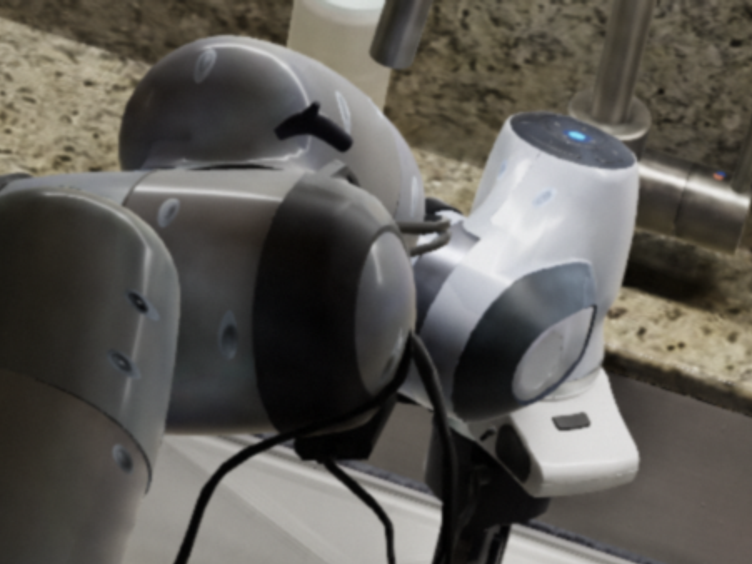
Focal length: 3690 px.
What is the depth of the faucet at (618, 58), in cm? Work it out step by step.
True size ~ 2.4 cm
Edges: (600, 54), (641, 64)
Apparent size = sqrt((641 - 600)**2 + (64 - 54)**2) = 42 px
Depth = focal length * true size / apparent size = 3690 * 2.4 / 42 = 210.9 cm
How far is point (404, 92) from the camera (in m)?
2.235
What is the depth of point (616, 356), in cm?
214.6
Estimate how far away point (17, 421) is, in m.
1.358
